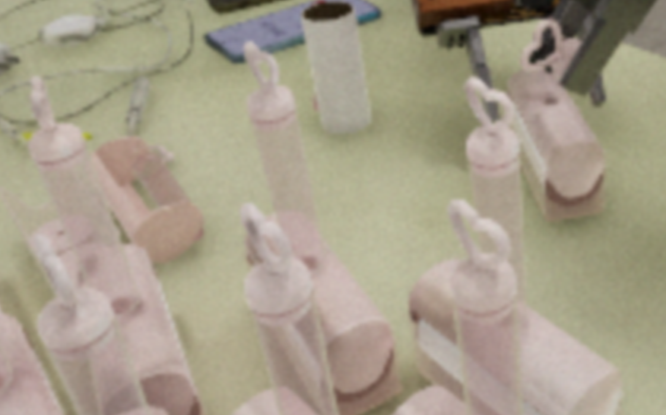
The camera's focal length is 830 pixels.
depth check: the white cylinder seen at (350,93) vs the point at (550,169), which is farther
The white cylinder seen at (350,93).
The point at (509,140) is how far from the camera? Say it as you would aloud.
Thirty-four centimetres.
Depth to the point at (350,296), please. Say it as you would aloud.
Forty-four centimetres.
